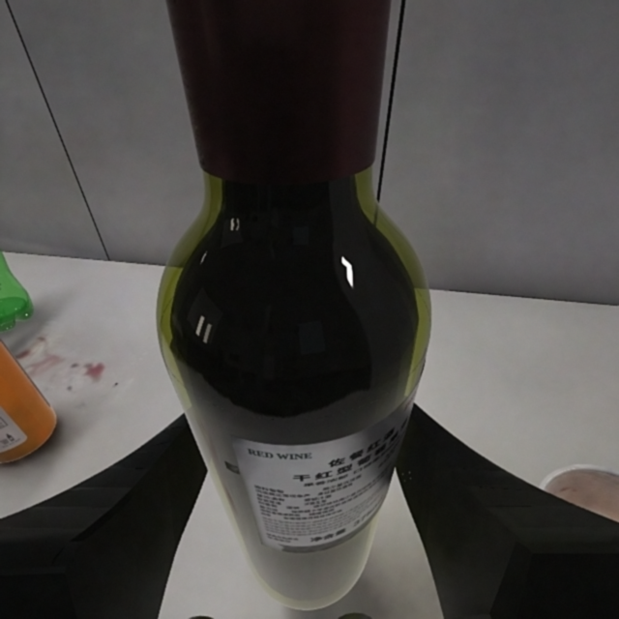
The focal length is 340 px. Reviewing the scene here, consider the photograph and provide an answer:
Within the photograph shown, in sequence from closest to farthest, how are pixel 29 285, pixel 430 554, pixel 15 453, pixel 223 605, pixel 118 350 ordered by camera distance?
1. pixel 430 554
2. pixel 223 605
3. pixel 15 453
4. pixel 118 350
5. pixel 29 285

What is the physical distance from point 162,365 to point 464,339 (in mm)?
323

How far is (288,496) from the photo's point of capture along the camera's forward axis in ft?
0.239

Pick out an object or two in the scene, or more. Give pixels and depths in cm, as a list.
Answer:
- dark wine bottle (289, 313): 5.1 cm

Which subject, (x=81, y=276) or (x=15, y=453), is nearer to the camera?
(x=15, y=453)

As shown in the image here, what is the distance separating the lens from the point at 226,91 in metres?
0.041

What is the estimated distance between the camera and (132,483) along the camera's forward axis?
7.0 cm

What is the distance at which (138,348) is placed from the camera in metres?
0.370

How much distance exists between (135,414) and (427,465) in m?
0.286

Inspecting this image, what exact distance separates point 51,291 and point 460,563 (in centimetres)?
55.2

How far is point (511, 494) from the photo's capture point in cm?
6.6

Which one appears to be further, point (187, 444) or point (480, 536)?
point (187, 444)

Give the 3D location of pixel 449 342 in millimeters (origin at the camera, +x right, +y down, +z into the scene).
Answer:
(152, 36, 371)

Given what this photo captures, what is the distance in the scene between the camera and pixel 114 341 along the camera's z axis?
379 millimetres

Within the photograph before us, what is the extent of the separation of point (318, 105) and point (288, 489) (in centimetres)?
6.9

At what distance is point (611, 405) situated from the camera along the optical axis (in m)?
0.303

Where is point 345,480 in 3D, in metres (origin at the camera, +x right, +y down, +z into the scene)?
(0.008, 0.036, 0.072)

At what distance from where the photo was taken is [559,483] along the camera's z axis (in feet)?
0.549
